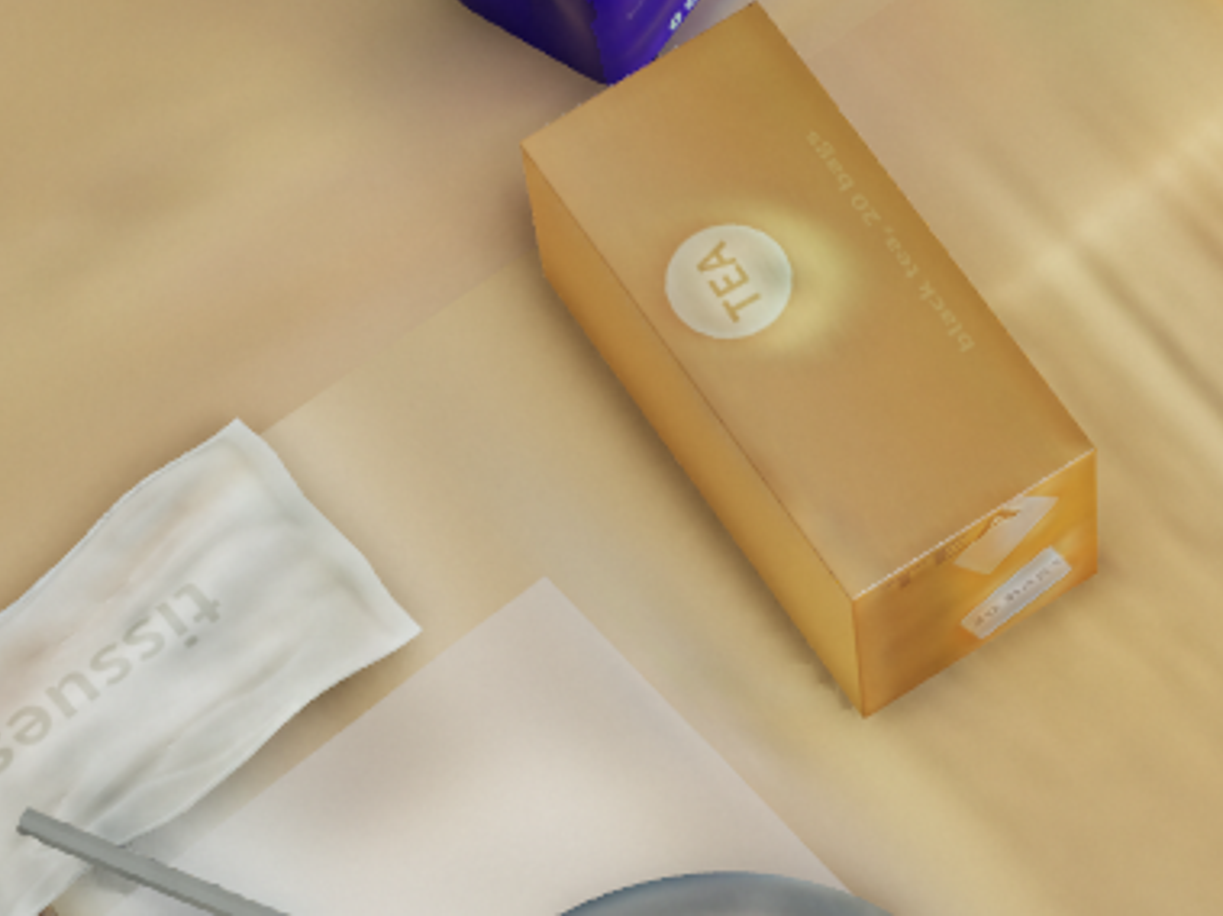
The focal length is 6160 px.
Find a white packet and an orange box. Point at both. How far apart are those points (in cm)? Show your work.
White packet: pixel (262, 588), depth: about 151.3 cm
Orange box: pixel (818, 398), depth: about 147.1 cm
Gap across the image: about 14.6 cm
Depth gap = 151.3 - 147.1 = 4.2 cm
Distance = sqrt(gap across the image^2 + depth gap^2) = sqrt(14.6^2 + 4.2^2) = 15.2 cm
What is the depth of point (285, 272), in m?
1.575
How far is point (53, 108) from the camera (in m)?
1.600
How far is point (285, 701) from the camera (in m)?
1.502
